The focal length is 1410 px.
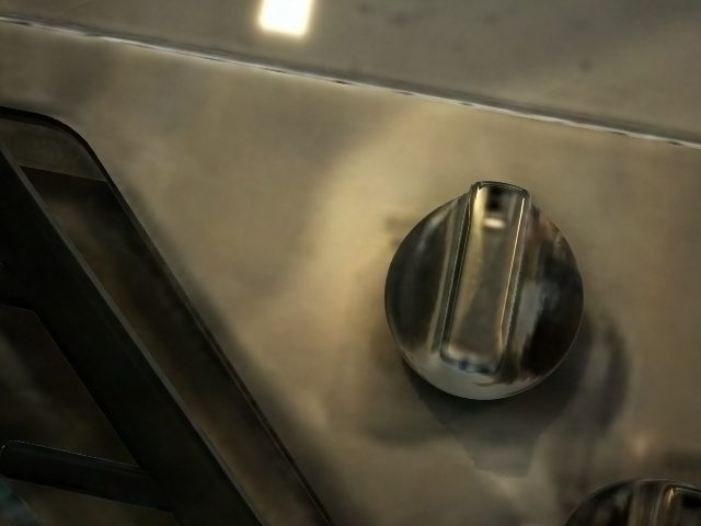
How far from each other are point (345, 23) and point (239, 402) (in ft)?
0.322

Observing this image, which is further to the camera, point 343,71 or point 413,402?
point 343,71

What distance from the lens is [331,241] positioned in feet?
1.102

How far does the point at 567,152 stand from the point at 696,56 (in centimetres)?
4.1

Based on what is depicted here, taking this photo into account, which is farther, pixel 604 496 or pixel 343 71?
pixel 343 71

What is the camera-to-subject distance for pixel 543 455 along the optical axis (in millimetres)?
323

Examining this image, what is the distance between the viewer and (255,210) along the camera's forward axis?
0.339 metres

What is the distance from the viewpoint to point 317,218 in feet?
1.106

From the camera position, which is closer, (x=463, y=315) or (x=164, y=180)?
(x=463, y=315)

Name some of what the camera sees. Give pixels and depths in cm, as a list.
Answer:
- hob knob [514, 285]: 28.5 cm
- hob grate [167, 426]: 29.0 cm

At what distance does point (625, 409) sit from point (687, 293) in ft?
0.101

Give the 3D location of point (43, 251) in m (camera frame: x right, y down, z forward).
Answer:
(-0.065, -0.002, 0.299)

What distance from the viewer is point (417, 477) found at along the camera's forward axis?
0.325 meters

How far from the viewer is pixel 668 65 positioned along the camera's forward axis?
1.125ft

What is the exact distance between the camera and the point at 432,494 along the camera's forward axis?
324 mm

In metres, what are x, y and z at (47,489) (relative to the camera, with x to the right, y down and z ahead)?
(-0.076, 0.056, 0.352)

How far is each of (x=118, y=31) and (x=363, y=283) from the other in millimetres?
91

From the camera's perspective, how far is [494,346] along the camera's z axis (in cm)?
28.2
